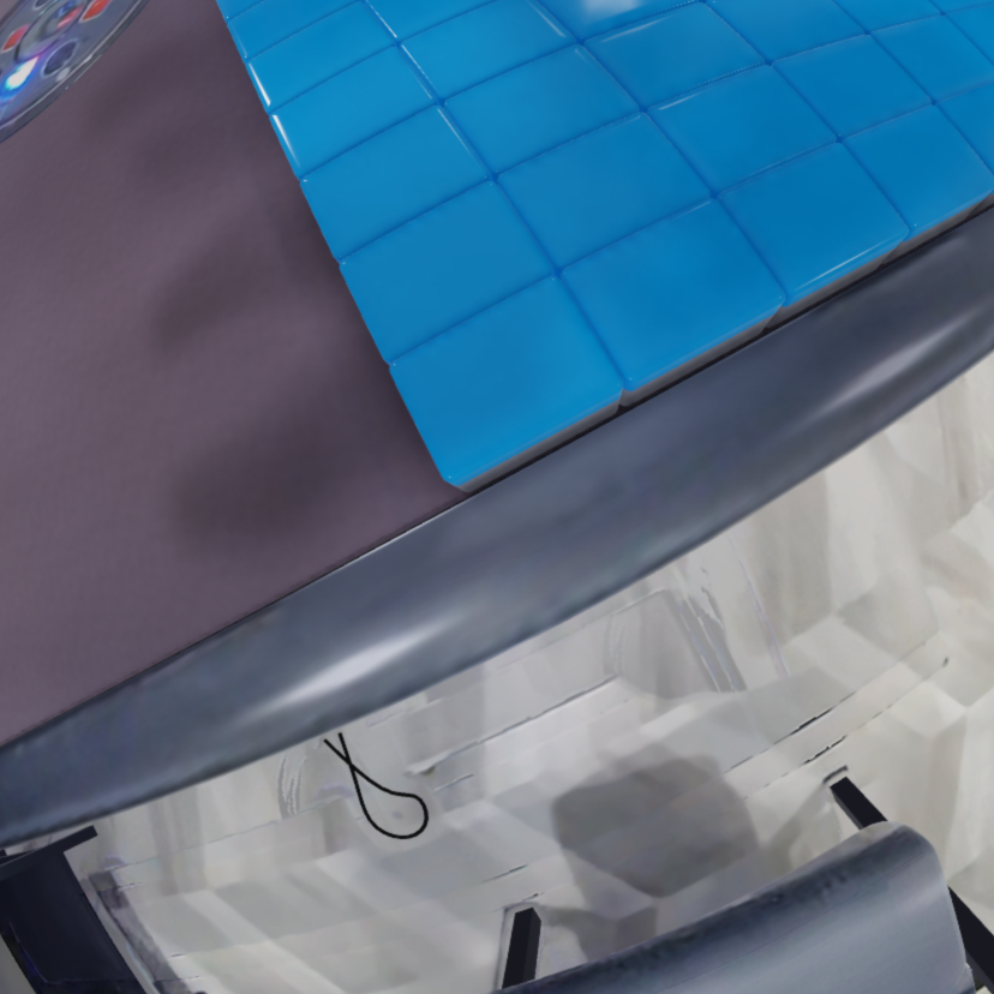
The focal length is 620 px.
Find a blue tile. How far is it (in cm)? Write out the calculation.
Location: (515, 373)
Edges: (420, 432), (596, 337)
Span in pixels = √((596 - 420)² + (432 - 337)²) = 200 px
Physical span ≈ 5.1 cm
Distance = focal length · physical span / span in pixels = 620 · 5.1 / 200 = 15.8 cm
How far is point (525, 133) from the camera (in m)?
0.164
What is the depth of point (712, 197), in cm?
15.8
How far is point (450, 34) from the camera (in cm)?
17.5
